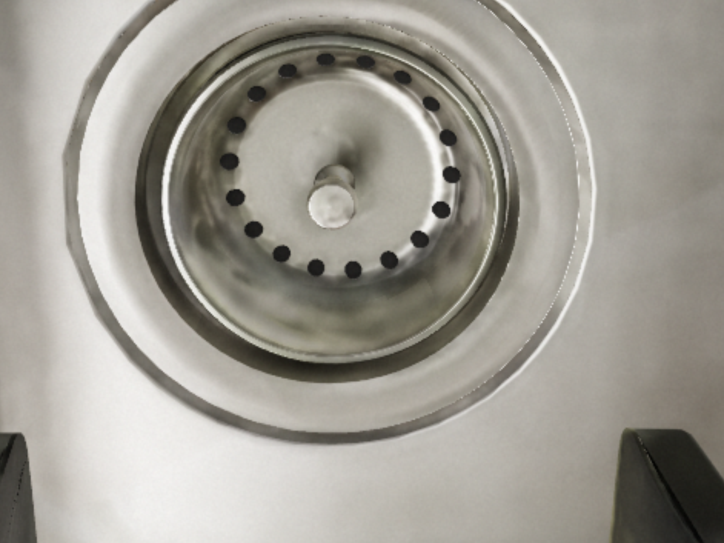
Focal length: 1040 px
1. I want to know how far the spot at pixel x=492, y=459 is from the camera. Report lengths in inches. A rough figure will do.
10 in
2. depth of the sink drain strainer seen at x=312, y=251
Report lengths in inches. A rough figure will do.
10 in
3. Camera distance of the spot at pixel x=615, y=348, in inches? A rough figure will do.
10 in
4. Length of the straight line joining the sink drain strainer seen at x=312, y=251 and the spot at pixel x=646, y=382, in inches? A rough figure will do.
3 in
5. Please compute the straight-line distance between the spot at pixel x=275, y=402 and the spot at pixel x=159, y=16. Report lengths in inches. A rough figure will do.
4 in
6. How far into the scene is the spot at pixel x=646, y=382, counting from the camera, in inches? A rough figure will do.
10 in
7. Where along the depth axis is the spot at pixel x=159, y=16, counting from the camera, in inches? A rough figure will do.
9 in
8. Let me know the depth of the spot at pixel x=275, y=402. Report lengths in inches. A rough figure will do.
10 in
